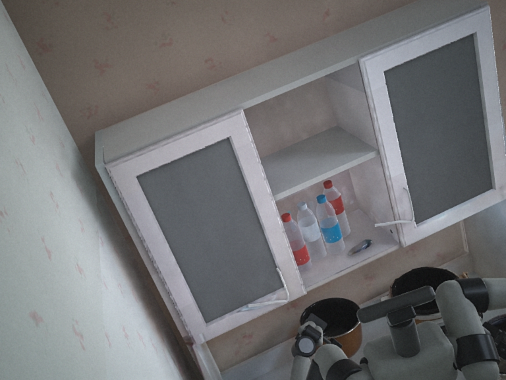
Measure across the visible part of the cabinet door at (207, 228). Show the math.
True size ≈ 38.2 cm
Edges: (149, 256), (273, 197)
Apparent size = sqrt((273 - 149)^2 + (256 - 197)^2) = 137 px
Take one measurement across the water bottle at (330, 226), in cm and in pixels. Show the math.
True size ≈ 6.3 cm
Edges: (320, 230), (339, 224)
Apparent size = sqrt((339 - 320)^2 + (230 - 224)^2) = 20 px
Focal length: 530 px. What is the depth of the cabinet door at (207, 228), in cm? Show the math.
Depth = focal length * true size / apparent size = 530 * 38.2 / 137 = 147.8 cm
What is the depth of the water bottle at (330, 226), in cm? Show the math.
Depth = focal length * true size / apparent size = 530 * 6.3 / 20 = 166.9 cm
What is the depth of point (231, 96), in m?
1.47
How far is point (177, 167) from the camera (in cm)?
139.6
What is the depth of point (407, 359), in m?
1.21
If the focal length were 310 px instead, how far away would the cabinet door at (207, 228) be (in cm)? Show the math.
Depth = focal length * true size / apparent size = 310 * 38.2 / 137 = 86.4 cm
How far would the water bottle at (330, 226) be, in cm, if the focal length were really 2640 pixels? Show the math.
Depth = focal length * true size / apparent size = 2640 * 6.3 / 20 = 831.6 cm
